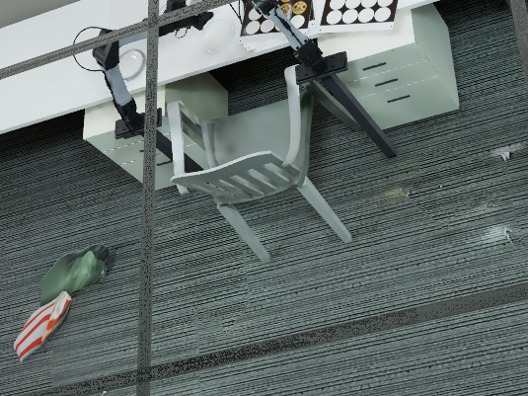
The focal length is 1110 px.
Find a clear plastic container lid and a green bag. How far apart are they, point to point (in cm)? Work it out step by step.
Clear plastic container lid: at (214, 39), depth ≈ 446.9 cm
Green bag: at (68, 277), depth ≈ 503.7 cm
Gap in the image plane ≈ 127.7 cm
Depth gap = 503.7 - 446.9 = 56.8 cm
Total distance = sqrt(gap in the image plane^2 + depth gap^2) = sqrt(127.7^2 + 56.8^2) = 139.8 cm
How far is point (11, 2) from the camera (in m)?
4.929
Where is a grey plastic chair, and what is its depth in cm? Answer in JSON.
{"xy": [241, 154], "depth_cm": 451.8}
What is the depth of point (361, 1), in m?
4.255
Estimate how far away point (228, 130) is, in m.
4.605
